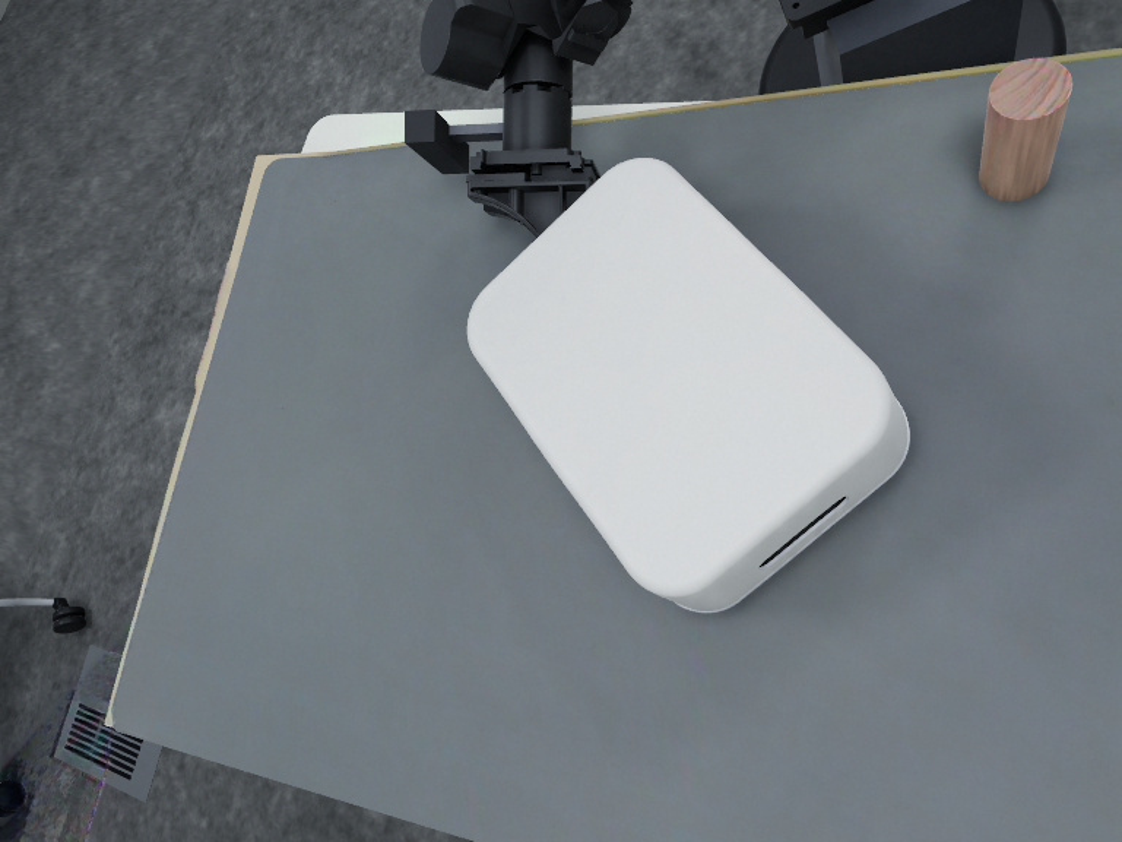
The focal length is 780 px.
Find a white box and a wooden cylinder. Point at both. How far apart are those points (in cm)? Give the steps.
White box: pixel (647, 364), depth ~ 50.8 cm
Wooden cylinder: pixel (1027, 114), depth ~ 46.9 cm
Gap in the image plane ~ 26.9 cm
Depth gap = 50.8 - 46.9 = 3.9 cm
Total distance = sqrt(gap in the image plane**2 + depth gap**2) = sqrt(26.9**2 + 3.9**2) = 27.2 cm
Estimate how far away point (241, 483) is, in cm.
77.1
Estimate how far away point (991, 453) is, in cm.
50.8
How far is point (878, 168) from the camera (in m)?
0.60
